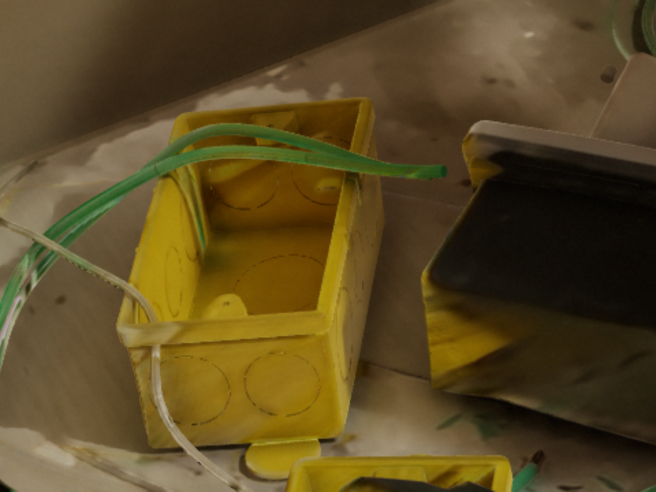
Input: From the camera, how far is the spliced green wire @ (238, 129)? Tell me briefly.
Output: It's about 922 mm away.
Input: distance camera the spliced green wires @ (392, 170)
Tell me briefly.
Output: Roughly 897 mm from the viewpoint.
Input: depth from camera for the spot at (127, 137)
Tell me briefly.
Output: About 1023 mm from the camera.
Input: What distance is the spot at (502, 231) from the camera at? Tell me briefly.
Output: The depth is 856 mm.
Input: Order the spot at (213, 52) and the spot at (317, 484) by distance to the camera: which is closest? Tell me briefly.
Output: The closer one is the spot at (317, 484).
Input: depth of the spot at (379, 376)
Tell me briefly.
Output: Roughly 910 mm.
